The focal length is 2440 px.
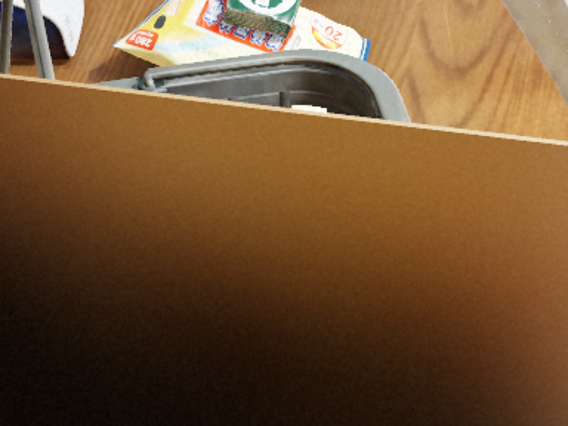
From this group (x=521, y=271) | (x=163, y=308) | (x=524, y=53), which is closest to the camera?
(x=521, y=271)

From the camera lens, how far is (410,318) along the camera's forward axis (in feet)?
4.142

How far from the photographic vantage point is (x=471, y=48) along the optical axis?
2233 millimetres

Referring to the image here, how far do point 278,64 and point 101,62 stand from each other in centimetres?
48.7

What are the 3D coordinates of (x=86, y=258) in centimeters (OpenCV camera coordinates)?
(-10.4, 2.4, 129.1)

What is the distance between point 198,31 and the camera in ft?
7.115

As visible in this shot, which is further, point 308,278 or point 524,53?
point 524,53

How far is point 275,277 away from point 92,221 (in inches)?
3.94

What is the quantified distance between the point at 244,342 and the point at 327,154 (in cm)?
14.6

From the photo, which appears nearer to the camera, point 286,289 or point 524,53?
point 286,289

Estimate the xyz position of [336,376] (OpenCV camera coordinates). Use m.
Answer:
(0.028, 0.087, 1.303)

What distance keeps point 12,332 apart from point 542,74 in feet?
3.144

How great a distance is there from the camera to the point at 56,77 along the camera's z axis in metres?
2.214

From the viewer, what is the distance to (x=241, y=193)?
4.049 feet

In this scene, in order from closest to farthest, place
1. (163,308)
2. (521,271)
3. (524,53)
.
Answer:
(521,271) < (163,308) < (524,53)

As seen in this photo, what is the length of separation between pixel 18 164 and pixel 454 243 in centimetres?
22.9

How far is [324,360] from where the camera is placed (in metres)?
1.297

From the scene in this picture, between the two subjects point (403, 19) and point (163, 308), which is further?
point (403, 19)

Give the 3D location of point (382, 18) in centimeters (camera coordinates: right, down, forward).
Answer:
(9.1, -18.1, 227.0)

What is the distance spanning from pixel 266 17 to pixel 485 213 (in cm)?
96.3

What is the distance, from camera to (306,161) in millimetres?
1210

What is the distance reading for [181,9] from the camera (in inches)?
85.71

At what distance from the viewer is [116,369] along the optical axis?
134.1cm
